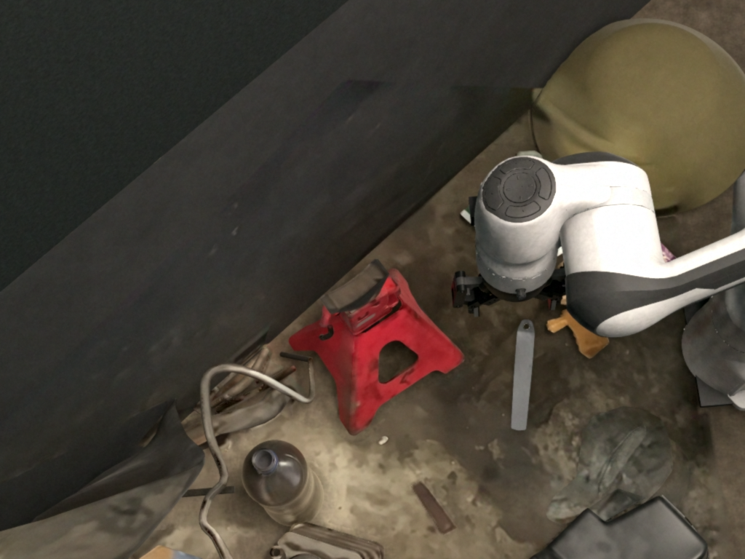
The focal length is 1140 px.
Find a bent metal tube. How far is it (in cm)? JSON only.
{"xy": [232, 368], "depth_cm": 148.5}
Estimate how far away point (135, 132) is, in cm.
108.3
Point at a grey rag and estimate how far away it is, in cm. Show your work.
Position in the image: (638, 458)
Edge pixels: (579, 456), (655, 492)
Span in pixels = √((655 − 579)² + (492 − 456)²) = 84 px
Actual span ≈ 11.4 cm
Distance from the camera = focal length × actual span ÷ span in pixels = 1140 × 11.4 ÷ 84 = 154.7 cm
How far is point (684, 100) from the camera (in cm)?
165.2
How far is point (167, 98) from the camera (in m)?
1.08
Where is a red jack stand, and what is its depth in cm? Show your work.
Position in the image: (337, 335)
Edge pixels: (329, 371), (421, 308)
Span in pixels = √((421 − 329)² + (371 − 308)²) = 112 px
Actual span ≈ 16.0 cm
Distance from the camera = focal length × actual span ÷ span in pixels = 1140 × 16.0 ÷ 112 = 162.9 cm
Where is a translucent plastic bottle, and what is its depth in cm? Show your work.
Position in the image: (277, 482)
Edge pixels: (261, 505), (305, 460)
Span in pixels = √((305 − 261)² + (505 − 460)²) = 63 px
Actual span ≈ 7.9 cm
Distance from the camera = focal length × actual span ÷ span in pixels = 1140 × 7.9 ÷ 63 = 143.0 cm
